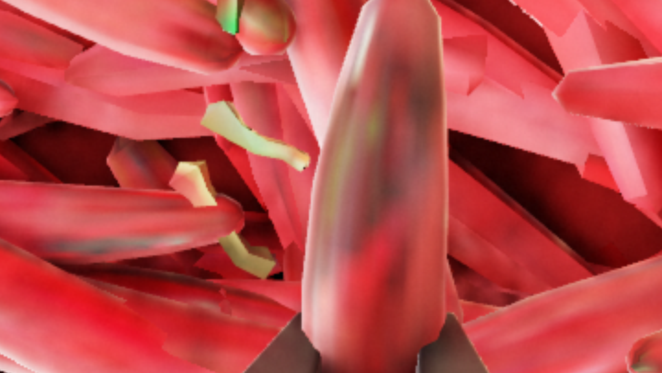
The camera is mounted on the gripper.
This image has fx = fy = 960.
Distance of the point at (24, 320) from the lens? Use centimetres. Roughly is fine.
18 cm
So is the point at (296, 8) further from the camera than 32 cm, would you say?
no
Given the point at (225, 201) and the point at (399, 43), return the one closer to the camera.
the point at (399, 43)
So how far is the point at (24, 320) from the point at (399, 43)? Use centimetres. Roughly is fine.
10 cm
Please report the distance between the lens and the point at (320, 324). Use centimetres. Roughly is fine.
11 cm
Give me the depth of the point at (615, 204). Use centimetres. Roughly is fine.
17 cm
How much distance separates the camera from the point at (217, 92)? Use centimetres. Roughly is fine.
19 cm
